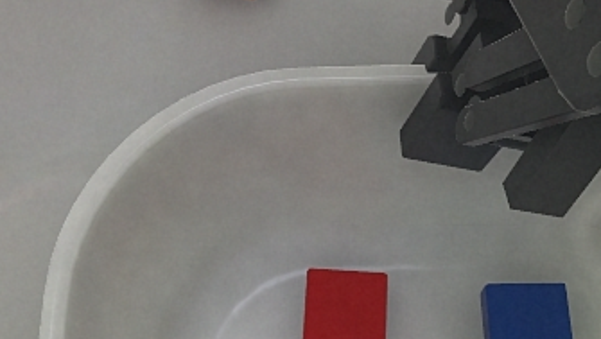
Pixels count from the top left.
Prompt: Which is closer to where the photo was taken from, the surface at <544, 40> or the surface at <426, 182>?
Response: the surface at <544, 40>

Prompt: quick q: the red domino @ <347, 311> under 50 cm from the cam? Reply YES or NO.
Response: YES

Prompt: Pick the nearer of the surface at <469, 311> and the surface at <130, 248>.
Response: the surface at <130, 248>

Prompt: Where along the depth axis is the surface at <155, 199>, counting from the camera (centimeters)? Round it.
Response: around 18 cm

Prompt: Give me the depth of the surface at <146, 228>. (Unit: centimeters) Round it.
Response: around 18 cm

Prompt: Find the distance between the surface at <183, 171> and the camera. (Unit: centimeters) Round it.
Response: around 18 cm

